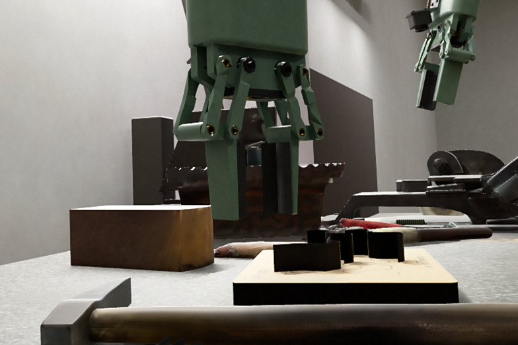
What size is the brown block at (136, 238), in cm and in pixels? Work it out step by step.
Actual size ≈ 17.1 cm
Endpoints: (70, 238), (213, 238)
Size in pixels = 213 - 70 = 143 px
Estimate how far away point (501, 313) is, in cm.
34.4
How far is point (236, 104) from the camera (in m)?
0.41
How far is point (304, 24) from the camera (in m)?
0.45
